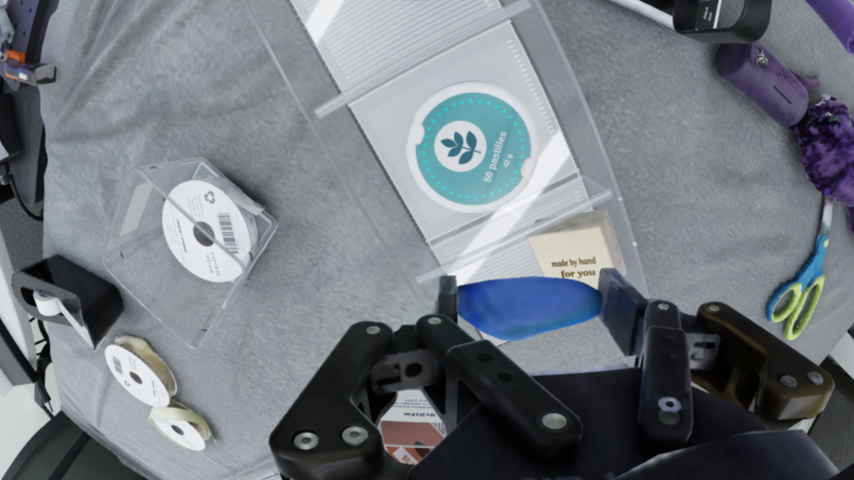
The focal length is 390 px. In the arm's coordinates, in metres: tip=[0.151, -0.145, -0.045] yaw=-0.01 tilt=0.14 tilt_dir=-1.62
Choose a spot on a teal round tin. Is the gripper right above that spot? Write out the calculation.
Teal round tin: at (498, 142)
Going straight down, the gripper lands at: (513, 240)
Gap right in the image ≈ -0.006 m
Gap up in the image ≈ 0.050 m
Image right, in the arm's axes = (cos(yaw), sin(yaw)) = (cos(-0.01), sin(-0.01)) = (1.000, -0.010)
Image up, in the arm's axes = (-sin(yaw), cos(yaw)) = (0.010, 1.000)
Move = gap right × image right + gap up × image up = -0.006 × (1.000, -0.010) + 0.050 × (0.010, 1.000) = (-0.005, 0.050) m
New position = tip + move = (0.151, -0.145) + (-0.005, 0.050) = (0.146, -0.095) m
Distance to move = √((-0.005)² + 0.050²) = 0.050 m
Lined up (within 0.02 m)? 0.050 ≥ 0.02, so no
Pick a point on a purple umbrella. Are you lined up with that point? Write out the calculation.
Purple umbrella: at (840, 141)
Going straight down, the gripper lands at: (513, 240)
Gap right in the image ≈ 0.262 m
Gap up in the image ≈ 0.068 m
Image right, in the arm's axes = (cos(yaw), sin(yaw)) = (cos(-0.01), sin(-0.01)) = (1.000, -0.010)
Image up, in the arm's axes = (-sin(yaw), cos(yaw)) = (0.010, 1.000)
Move = gap right × image right + gap up × image up = 0.262 × (1.000, -0.010) + 0.068 × (0.010, 1.000) = (0.263, 0.065) m
New position = tip + move = (0.151, -0.145) + (0.263, 0.065) = (0.414, -0.080) m
Distance to move = √(0.263² + 0.065²) = 0.271 m
Lined up (within 0.02 m)? 0.271 ≥ 0.02, so no
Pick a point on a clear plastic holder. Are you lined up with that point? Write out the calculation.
Clear plastic holder: at (194, 318)
Going straight down, the gripper lands at: (513, 240)
Gap right in the image ≈ -0.221 m
Gap up in the image ≈ -0.065 m
Image right, in the arm's axes = (cos(yaw), sin(yaw)) = (cos(-0.01), sin(-0.01)) = (1.000, -0.010)
Image up, in the arm's axes = (-sin(yaw), cos(yaw)) = (0.010, 1.000)
Move = gap right × image right + gap up × image up = -0.221 × (1.000, -0.010) + (-0.065) × (0.010, 1.000) = (-0.222, -0.063) m
New position = tip + move = (0.151, -0.145) + (-0.222, -0.063) = (-0.071, -0.208) m
Distance to move = √((-0.222)² + (-0.063)²) = 0.231 m
Lined up (within 0.02 m)? 0.231 ≥ 0.02, so no
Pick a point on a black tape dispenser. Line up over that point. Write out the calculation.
Black tape dispenser: at (87, 308)
Going straight down, the gripper lands at: (513, 240)
Gap right in the image ≈ -0.375 m
Gap up in the image ≈ -0.082 m
Image right, in the arm's axes = (cos(yaw), sin(yaw)) = (cos(-0.01), sin(-0.01)) = (1.000, -0.010)
Image up, in the arm's axes = (-sin(yaw), cos(yaw)) = (0.010, 1.000)
Move = gap right × image right + gap up × image up = -0.375 × (1.000, -0.010) + (-0.082) × (0.010, 1.000) = (-0.376, -0.078) m
New position = tip + move = (0.151, -0.145) + (-0.376, -0.078) = (-0.225, -0.223) m
Distance to move = √((-0.376)² + (-0.078)²) = 0.384 m
Lined up before moving (within 0.02 m)? 0.384 ≥ 0.02, so no
